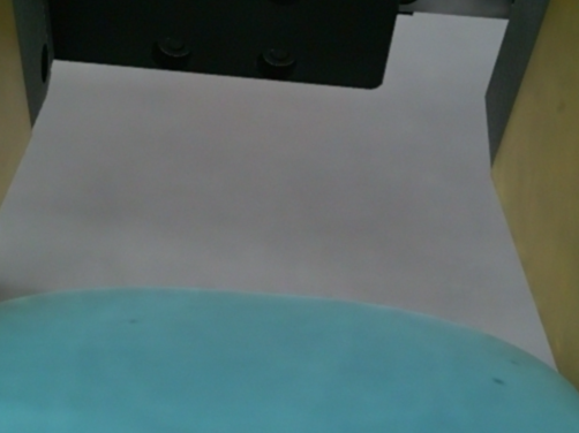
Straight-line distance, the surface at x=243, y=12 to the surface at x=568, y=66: 0.055 metres.
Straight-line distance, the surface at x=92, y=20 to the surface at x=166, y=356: 0.082 metres.
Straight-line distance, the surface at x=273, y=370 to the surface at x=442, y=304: 0.185 metres.
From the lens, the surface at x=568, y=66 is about 0.114 metres away.
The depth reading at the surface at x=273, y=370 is 0.086 metres.
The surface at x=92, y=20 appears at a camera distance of 0.155 metres.
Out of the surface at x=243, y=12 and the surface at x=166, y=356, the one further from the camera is the surface at x=243, y=12.
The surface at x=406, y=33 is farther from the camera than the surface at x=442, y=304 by 0.105 metres.
